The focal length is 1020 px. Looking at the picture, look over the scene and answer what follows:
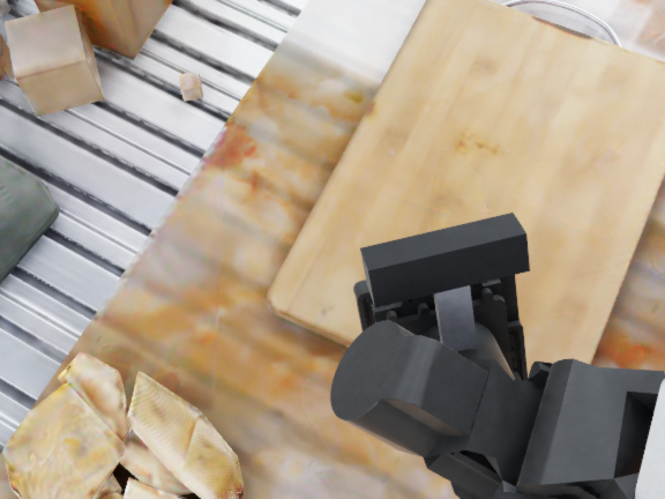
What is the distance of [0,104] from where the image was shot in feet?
2.933

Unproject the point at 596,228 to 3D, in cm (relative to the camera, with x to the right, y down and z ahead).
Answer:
(20.4, -1.7, 78.6)

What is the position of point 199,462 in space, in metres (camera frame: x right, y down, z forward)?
(-0.091, 0.145, 0.700)

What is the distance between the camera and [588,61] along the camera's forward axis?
0.850 metres

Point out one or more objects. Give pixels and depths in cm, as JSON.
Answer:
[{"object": "light brown block", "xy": [52, 51], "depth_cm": 82.8}]

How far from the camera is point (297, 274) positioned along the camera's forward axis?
2.564ft

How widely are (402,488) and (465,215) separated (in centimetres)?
21.5

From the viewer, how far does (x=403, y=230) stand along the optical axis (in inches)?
31.22

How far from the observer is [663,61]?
847 mm

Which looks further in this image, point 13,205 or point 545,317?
point 13,205

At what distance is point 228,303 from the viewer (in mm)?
792

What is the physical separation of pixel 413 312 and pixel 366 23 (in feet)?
1.193

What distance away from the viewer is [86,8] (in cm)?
84.4

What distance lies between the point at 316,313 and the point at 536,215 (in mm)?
188

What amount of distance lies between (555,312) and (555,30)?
0.257 m

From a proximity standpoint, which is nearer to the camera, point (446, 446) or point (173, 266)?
point (446, 446)

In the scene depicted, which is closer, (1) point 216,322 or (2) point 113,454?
(2) point 113,454

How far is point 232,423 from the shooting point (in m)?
0.752
